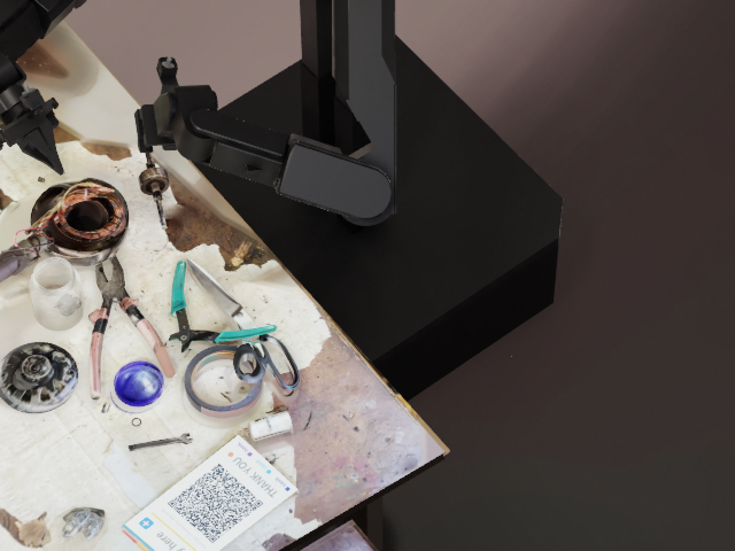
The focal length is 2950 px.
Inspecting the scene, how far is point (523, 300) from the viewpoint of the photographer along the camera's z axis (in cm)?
530.8

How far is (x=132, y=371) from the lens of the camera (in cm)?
442.1

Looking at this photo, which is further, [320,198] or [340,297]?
[340,297]

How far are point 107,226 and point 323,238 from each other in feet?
2.676

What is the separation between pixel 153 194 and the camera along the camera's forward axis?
4573 millimetres

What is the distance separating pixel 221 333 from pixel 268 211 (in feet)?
2.811

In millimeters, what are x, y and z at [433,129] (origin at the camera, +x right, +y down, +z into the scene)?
(120, -267, 5365)

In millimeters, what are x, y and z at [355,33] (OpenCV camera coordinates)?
(-18, -356, 4344)

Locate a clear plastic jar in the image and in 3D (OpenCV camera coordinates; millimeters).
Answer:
(57, 286), at (-472, 17, 4498)

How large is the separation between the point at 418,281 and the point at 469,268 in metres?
0.094

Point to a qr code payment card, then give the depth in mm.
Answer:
[229,497], 4294 mm

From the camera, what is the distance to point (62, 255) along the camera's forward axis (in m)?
4.479

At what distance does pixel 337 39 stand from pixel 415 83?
3.522 ft

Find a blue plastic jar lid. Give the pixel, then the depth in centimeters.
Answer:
(130, 387), 440.5 centimeters

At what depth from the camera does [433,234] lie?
523.3cm

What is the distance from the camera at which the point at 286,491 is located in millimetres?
4300

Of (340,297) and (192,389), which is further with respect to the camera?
(340,297)

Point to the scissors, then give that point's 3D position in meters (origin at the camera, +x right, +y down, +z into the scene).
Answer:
(262, 359), at (-0.157, 0.126, 4.395)

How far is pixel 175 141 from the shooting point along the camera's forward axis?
4.412 m

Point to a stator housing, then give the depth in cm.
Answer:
[99,220], 455.7 cm

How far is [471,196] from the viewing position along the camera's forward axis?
5279 mm

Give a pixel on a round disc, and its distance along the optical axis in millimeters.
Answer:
[21, 373], 4385 millimeters
